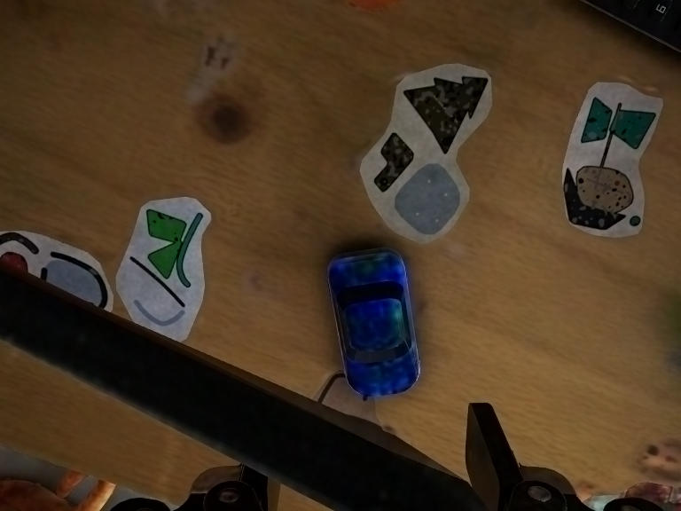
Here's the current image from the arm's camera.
### Work out whether point (528, 425) or point (387, 141) is the more distant one.
Point (528, 425).

### Say how far point (387, 141) is from point (137, 180). In centimetres, please. A rough figure will do.
10 cm.

### Under 30 cm from the camera, point (678, 88)?
Yes.

### What's the range from the camera to point (129, 272)? In centimetres, please. A rough figure will do.
27 cm.

### Report the point-to-point distance between point (548, 354) and point (528, 425). In centimetres, please. A rough figure will do.
4 cm.

